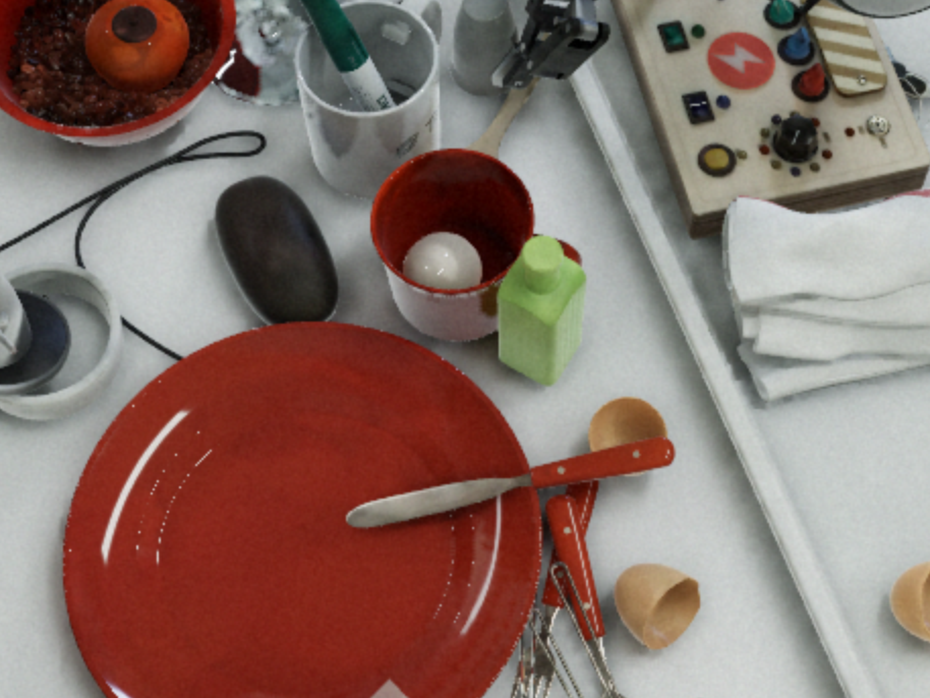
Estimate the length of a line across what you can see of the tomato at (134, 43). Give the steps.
Real span ~ 6.2 cm
Endpoints: (85, 43), (189, 43)
Apparent span = 189 - 85 = 104 px
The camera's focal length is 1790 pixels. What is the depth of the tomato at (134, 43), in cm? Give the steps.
Distance from the camera = focal length * real span / apparent span = 1790 * 6.2 / 104 = 106.7 cm
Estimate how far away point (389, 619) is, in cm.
96.1
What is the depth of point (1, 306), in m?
0.974
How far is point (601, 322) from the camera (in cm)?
105.5
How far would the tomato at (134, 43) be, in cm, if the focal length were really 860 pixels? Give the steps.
Distance from the camera = focal length * real span / apparent span = 860 * 6.2 / 104 = 51.3 cm
